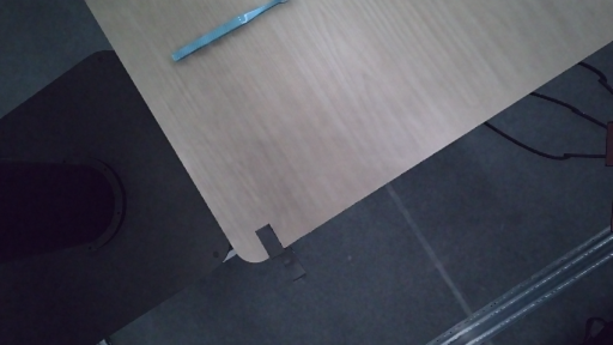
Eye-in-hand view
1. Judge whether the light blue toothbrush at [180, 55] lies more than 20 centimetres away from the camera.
Yes
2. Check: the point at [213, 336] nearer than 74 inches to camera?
Yes
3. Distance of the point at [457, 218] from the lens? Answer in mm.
Around 948 millimetres
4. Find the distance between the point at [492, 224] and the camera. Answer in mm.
Around 937 millimetres
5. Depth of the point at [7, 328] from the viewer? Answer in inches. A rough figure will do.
Around 25 inches
